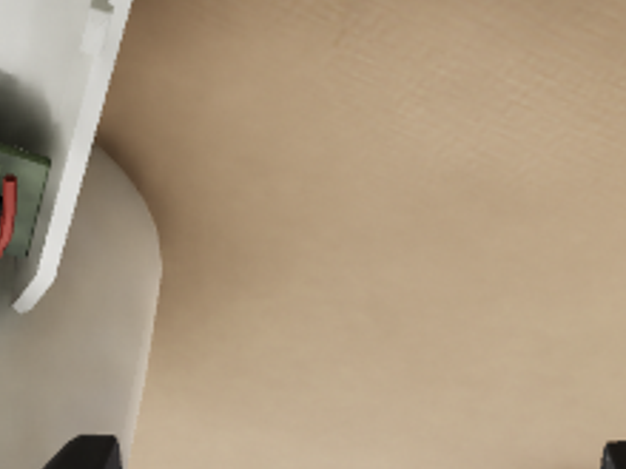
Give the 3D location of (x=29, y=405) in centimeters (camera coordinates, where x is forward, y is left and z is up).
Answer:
(15.1, 2.6, -1.6)

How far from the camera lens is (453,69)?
0.160 m

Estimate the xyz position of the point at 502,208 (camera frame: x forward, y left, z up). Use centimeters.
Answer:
(17.5, -2.0, 0.3)

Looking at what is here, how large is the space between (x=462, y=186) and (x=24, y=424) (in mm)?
53

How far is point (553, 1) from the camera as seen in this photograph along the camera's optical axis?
151mm

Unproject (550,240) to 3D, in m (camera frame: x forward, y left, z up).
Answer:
(0.177, -0.026, -0.001)

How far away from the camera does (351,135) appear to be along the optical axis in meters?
0.169

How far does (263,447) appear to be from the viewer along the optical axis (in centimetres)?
21.8

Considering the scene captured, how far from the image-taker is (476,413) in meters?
0.205

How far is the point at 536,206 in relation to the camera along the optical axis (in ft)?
0.569

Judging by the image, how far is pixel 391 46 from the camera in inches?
6.25

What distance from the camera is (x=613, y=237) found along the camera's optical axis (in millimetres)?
176

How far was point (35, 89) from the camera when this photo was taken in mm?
146

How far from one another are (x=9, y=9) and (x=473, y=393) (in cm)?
8.6
